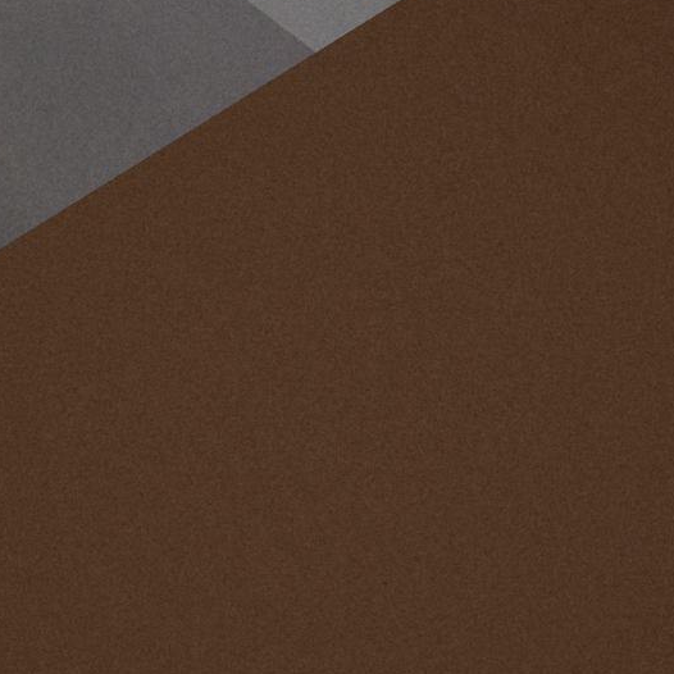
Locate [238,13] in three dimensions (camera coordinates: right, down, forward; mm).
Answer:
(-34, -113, 736)

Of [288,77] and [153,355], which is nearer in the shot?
[153,355]

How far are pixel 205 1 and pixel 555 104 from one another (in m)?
0.323

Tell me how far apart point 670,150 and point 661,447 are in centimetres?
8.3

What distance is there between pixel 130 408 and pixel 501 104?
120 mm

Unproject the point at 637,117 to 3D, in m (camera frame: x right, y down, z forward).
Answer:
(0.063, -0.046, 0.446)

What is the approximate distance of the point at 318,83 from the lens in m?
0.430

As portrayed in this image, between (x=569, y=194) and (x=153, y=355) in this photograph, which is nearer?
(x=153, y=355)

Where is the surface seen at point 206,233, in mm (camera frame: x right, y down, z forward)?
(-24, -19, 395)

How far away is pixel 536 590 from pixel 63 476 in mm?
81

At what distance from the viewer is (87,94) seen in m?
0.814

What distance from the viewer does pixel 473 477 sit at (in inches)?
14.54

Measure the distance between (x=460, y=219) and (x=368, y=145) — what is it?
2.5 centimetres

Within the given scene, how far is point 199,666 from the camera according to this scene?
1.085 ft

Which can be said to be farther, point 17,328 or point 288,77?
point 288,77

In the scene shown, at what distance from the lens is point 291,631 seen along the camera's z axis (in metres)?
0.339

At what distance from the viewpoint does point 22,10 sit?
0.820 m

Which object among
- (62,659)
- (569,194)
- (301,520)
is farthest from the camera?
(569,194)

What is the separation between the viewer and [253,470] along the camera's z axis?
359 mm

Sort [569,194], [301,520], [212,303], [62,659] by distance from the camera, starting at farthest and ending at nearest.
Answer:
1. [569,194]
2. [212,303]
3. [301,520]
4. [62,659]

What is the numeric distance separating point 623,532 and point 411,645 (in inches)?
1.90

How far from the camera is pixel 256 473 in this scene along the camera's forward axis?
359mm

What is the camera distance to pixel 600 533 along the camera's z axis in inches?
14.45
